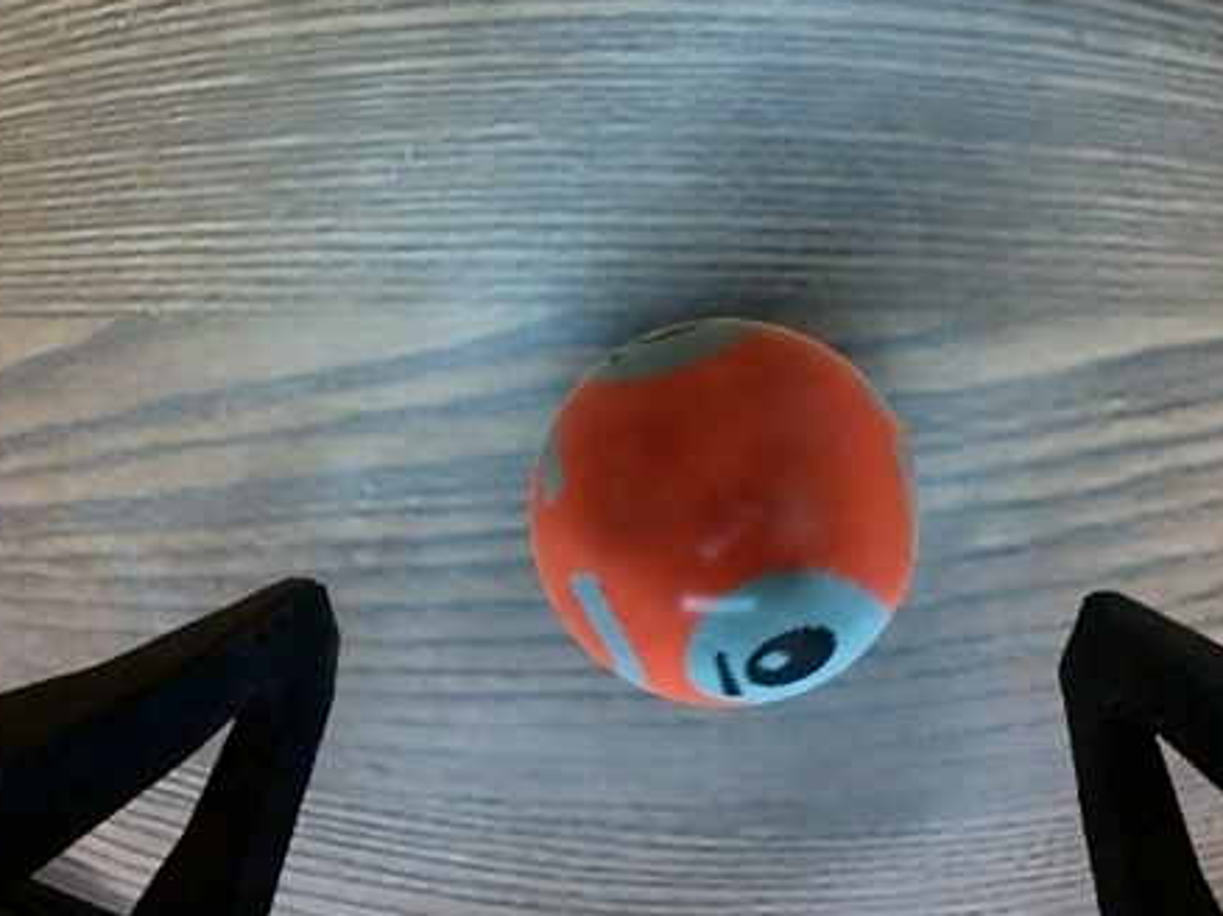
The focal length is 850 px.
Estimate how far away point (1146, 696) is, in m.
0.070
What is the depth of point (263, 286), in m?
0.161
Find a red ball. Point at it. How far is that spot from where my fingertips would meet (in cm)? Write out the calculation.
Where the fingertips would meet: pixel (702, 651), depth: about 9.4 cm
Red ball: pixel (710, 537), depth: about 9.8 cm
Ahead = object depth - fingertip depth = 9.8 - 9.4 = 0.4 cm
Right of the fingertips: about 0.1 cm
Down from the fingertips: about -1.3 cm
Total distance = sqrt(ahead^2 + right^2 + down^2) = sqrt(0.4^2 + 0.1^2 + (-1.3)^2) = 1.4 cm
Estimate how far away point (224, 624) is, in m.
0.077
